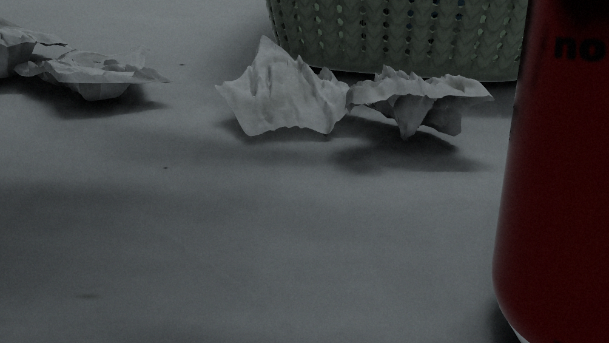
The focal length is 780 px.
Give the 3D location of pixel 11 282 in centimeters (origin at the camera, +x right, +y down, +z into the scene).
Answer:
(-6.8, 2.6, 18.4)

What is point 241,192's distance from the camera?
0.234 meters

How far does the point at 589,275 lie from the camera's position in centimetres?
13.8

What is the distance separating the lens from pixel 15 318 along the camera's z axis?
0.560ft

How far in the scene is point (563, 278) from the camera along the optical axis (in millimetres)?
142

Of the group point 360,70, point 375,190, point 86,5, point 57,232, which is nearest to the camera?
point 57,232

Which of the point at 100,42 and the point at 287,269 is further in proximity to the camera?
the point at 100,42

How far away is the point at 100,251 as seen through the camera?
198 mm

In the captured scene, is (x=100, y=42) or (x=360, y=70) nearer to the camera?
(x=360, y=70)

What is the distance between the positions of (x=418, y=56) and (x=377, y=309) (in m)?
0.181

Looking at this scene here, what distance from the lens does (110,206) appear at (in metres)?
0.223

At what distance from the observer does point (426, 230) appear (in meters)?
0.215

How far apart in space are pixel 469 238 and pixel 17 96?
0.191 m

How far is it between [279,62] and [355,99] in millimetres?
59

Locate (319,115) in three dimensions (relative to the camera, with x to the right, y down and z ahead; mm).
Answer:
(6, -20, 282)

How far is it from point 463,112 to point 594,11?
18.6 cm

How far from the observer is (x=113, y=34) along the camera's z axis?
0.410m
